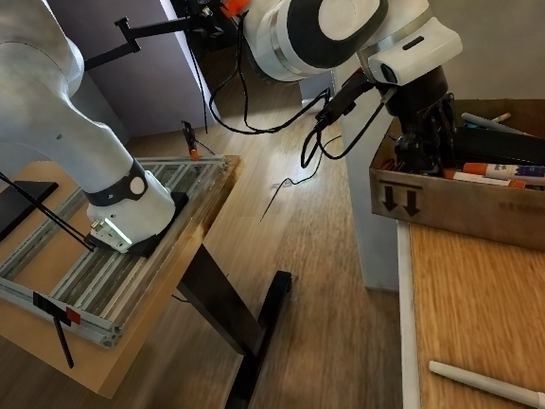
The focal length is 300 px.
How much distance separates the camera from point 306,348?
1139 mm

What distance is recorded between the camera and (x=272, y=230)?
160.0 cm

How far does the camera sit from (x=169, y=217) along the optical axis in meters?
0.632

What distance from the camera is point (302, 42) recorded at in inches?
12.22

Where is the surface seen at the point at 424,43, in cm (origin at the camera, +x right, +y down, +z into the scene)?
(15.7, -16.9, 33.1)

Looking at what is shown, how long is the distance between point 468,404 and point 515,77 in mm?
578

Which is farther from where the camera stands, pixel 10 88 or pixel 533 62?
pixel 533 62

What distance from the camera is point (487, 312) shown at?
39.8 cm

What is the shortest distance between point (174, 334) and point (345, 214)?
3.253 feet

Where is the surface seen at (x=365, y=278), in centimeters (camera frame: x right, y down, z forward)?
(35.8, 29.0, 121.3)

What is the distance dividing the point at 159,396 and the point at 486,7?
4.836 ft

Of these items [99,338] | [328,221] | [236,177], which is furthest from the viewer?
[328,221]

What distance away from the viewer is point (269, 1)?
39.5cm

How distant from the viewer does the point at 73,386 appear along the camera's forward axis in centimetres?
125.4

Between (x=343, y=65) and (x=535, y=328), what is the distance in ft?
1.712

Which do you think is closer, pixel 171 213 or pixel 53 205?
pixel 171 213

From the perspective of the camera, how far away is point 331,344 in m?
1.130
